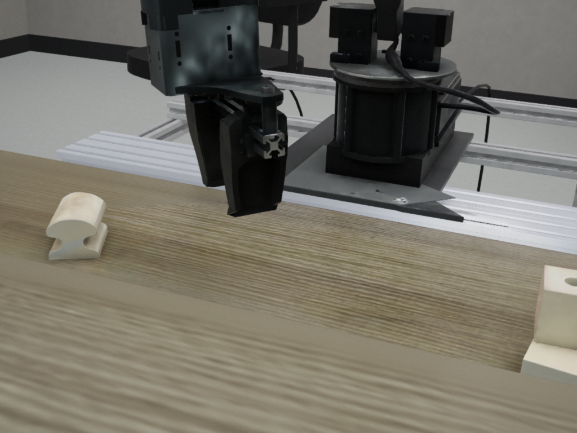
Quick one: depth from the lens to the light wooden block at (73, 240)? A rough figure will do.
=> I'd estimate 50 centimetres.
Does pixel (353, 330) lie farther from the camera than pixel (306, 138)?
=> No.
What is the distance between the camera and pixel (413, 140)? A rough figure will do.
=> It's about 66 centimetres away.
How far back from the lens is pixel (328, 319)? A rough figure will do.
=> The camera is 45 centimetres from pixel (328, 319).
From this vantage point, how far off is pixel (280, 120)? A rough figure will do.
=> Looks like 34 centimetres.
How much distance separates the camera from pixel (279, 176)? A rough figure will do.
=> It's roughly 36 centimetres from the lens.
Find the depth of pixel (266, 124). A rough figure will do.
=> It's roughly 33 centimetres from the lens.
